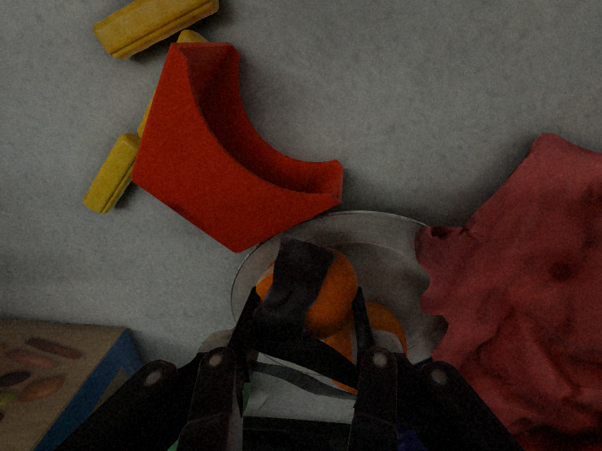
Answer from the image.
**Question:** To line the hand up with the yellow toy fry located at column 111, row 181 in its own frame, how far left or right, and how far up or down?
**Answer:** Left: 0.099 meters and up: 0.063 meters

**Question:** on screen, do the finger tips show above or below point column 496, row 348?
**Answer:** Above

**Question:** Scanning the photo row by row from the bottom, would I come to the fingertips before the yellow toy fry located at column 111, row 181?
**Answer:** Yes

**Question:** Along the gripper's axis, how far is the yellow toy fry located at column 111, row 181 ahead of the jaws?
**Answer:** 0.012 meters

